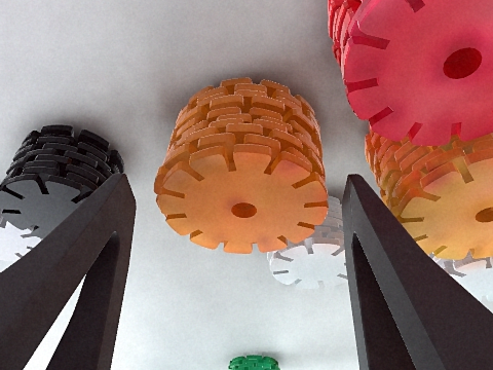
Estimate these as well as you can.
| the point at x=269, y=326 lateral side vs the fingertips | right |
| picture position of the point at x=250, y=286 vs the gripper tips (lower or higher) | lower |
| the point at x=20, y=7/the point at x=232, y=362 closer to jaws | the point at x=20, y=7 |
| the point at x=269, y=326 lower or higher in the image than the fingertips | lower |
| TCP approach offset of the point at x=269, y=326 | 2 centimeters |
